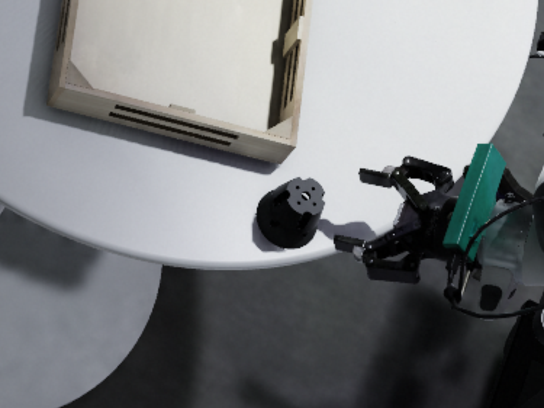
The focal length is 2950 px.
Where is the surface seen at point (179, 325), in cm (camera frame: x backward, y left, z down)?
(-445.8, 14.0, 18.4)

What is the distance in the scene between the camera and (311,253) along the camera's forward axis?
3.349 meters

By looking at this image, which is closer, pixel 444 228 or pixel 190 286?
pixel 444 228

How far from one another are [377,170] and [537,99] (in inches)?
57.14

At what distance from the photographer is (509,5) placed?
140.54 inches

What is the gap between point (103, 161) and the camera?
330.5 centimetres

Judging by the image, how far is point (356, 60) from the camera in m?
3.467

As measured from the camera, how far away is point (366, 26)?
3.489 m

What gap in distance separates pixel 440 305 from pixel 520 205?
5.237 ft

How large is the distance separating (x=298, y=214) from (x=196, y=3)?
29.9cm

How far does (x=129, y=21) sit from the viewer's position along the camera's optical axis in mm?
3383

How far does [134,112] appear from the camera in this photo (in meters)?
3.302

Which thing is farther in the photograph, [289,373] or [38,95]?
[289,373]

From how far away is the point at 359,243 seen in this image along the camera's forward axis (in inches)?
128.19

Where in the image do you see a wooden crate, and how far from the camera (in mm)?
(213,57), 3402 mm

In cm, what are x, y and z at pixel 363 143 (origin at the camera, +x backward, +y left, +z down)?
(-342.7, -10.6, -7.1)

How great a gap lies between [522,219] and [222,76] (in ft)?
1.365
